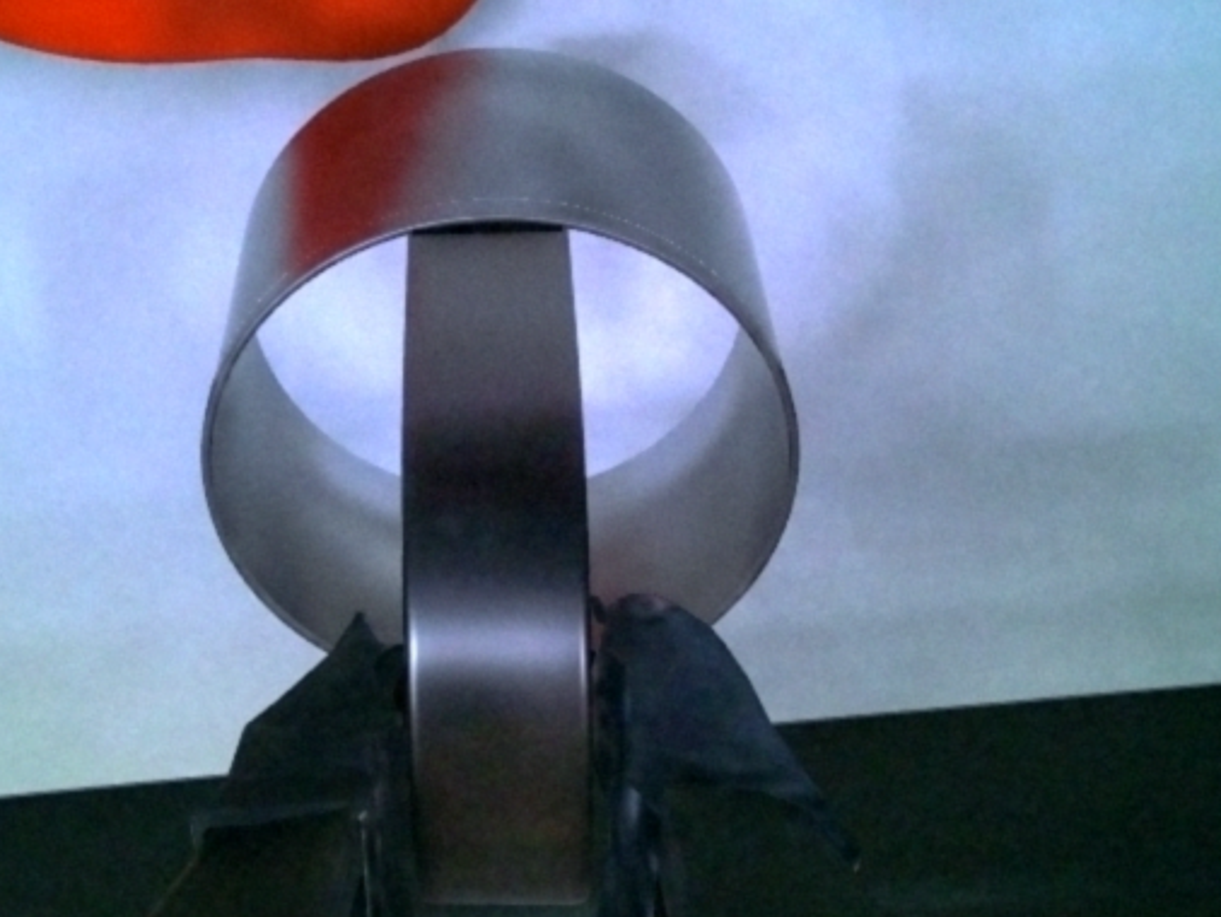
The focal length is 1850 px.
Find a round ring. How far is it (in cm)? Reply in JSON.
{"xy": [440, 131], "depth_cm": 16.8}
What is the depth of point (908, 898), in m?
0.332
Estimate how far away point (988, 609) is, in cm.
28.9
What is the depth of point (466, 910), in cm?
33.5
